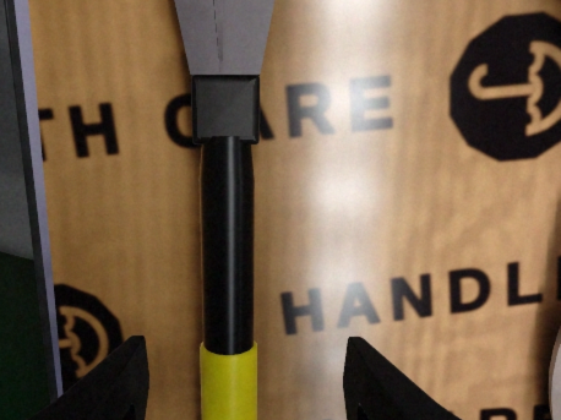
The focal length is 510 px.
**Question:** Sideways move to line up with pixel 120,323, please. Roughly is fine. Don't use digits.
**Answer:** left by three centimetres

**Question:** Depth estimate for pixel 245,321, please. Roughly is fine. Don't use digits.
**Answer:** twelve centimetres

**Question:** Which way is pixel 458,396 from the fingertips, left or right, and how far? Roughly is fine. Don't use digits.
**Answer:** right by six centimetres

